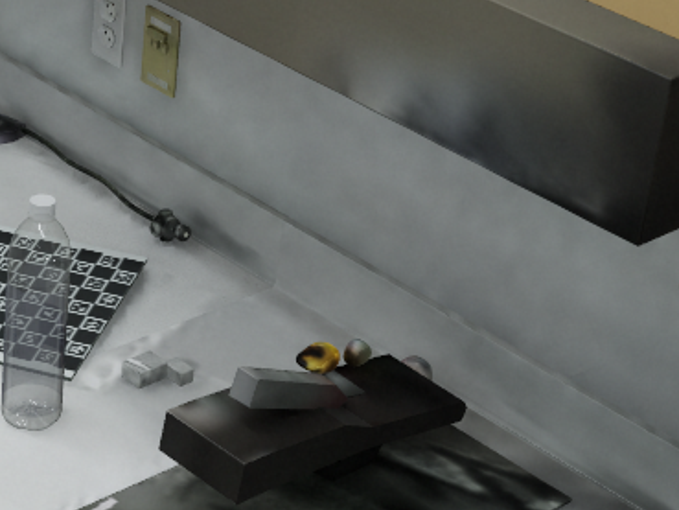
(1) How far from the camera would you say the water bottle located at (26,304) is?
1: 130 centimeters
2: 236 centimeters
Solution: 2
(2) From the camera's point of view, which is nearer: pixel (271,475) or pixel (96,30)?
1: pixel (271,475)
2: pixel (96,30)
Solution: 1
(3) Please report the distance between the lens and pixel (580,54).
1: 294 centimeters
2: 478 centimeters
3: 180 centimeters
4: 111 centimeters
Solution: 3
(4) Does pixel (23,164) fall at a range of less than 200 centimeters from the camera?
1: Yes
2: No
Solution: 2
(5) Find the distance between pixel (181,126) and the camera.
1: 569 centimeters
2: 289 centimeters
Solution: 2
